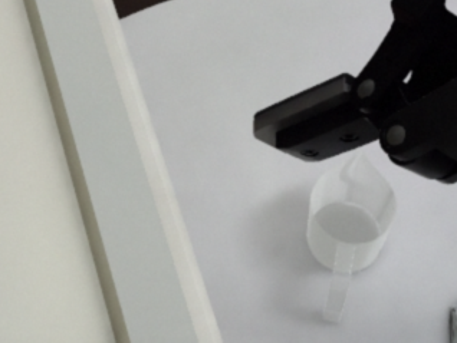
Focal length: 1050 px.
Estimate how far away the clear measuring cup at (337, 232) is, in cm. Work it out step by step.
Physical size: about 7.6 cm
Endpoints: (307, 218), (379, 252)
Size in the image = sqrt((379 - 307)^2 + (252 - 218)^2) = 80 px
Distance from the camera = focal length * physical size / size in the image = 1050 * 7.6 / 80 = 99.8 cm
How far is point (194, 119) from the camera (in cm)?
108.5
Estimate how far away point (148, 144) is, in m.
0.162
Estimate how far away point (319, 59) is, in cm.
112.1
